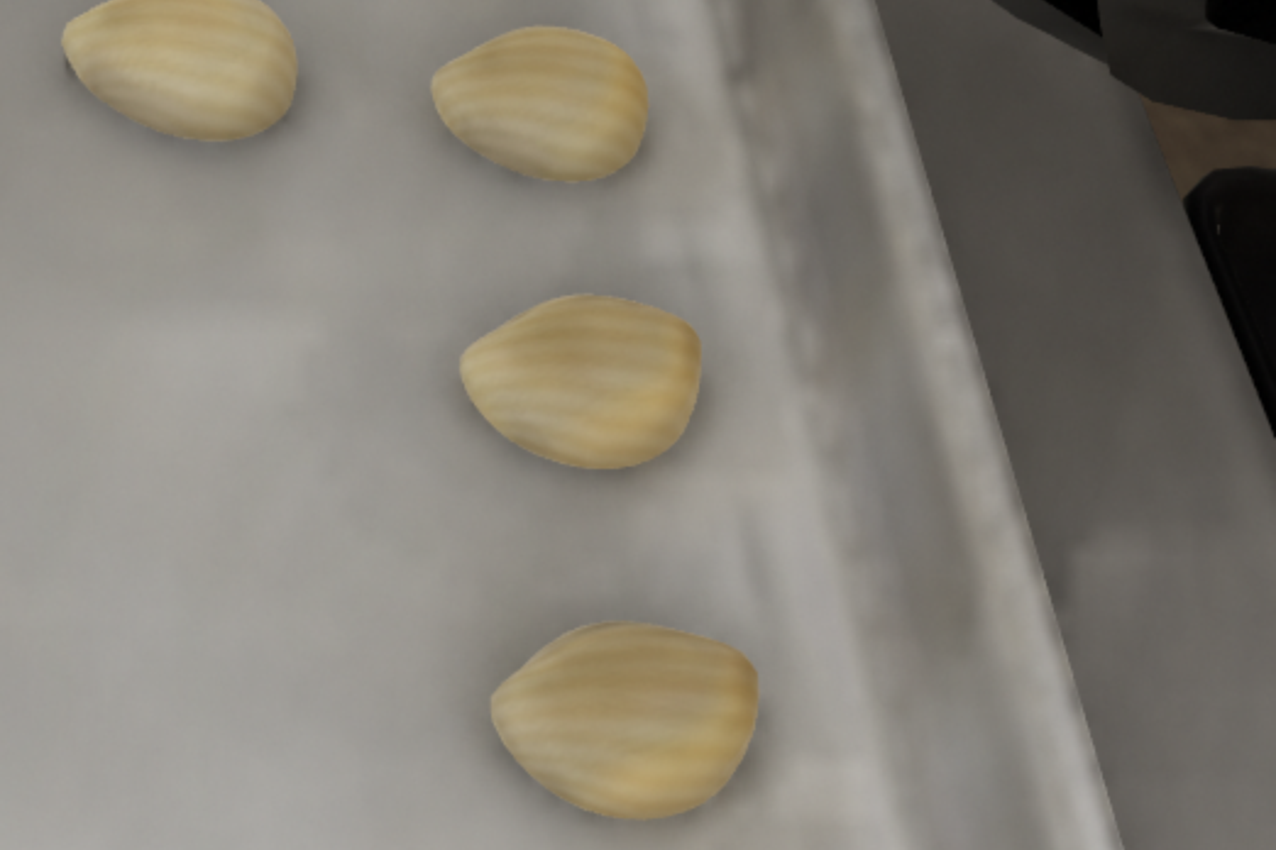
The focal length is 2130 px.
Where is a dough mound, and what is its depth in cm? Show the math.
Pixel: (135, 54)
Edges: (66, 26), (295, 84)
Size in the image = √((295 − 66)² + (84 − 26)²) = 236 px
Physical size ≈ 3.7 cm
Distance from the camera = focal length × physical size ÷ size in the image = 2130 × 3.7 ÷ 236 = 33.4 cm
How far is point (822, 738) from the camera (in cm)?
30.9
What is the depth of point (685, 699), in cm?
28.7
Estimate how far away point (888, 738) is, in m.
0.31
